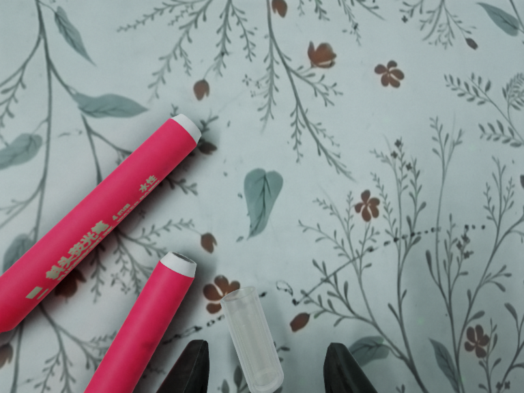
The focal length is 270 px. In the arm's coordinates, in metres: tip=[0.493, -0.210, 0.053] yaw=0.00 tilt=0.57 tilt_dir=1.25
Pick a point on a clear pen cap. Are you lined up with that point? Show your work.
Clear pen cap: at (249, 314)
Going straight down, the gripper lands at: (261, 346)
Offset right in the image ~ -0.005 m
Offset up in the image ~ 0.011 m
Image right, in the arm's axes = (cos(yaw), sin(yaw)) = (cos(0.00), sin(0.00)) = (1.000, 0.000)
Image up, in the arm's axes = (-sin(yaw), cos(yaw)) = (0.000, 1.000)
Move = offset right * image right + offset up * image up = -0.005 * (1.000, 0.000) + 0.011 * (0.000, 1.000) = (-0.005, 0.011) m
Target = tip + move = (0.493, -0.210) + (-0.005, 0.011) = (0.488, -0.199) m
Length of the move = sqrt((-0.005)**2 + 0.011**2) = 0.012 m
Lined up (within 0.02 m)? 0.012 < 0.02, so yes
